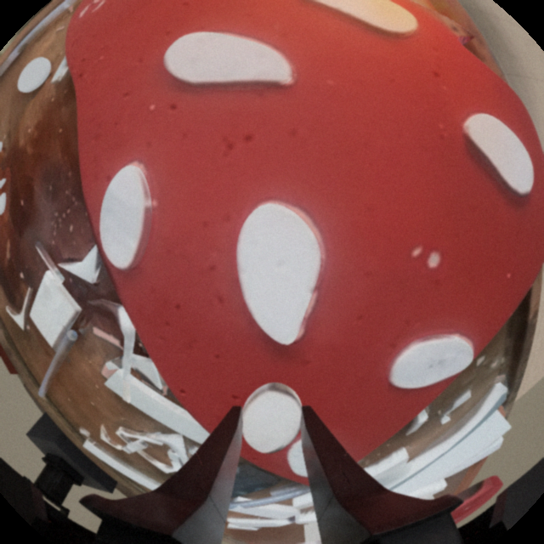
How far from the camera would you say the spot at (419, 211) is in millimetres? Just the number.
88

Tell me the depth offset from the spot at (342, 247) to the small square white block at (62, 307). (Unit: millimetres) Just the number.
22

Could you estimate how far the small white scrap at (19, 320) is from the camera in millimetres? Just the number.
123

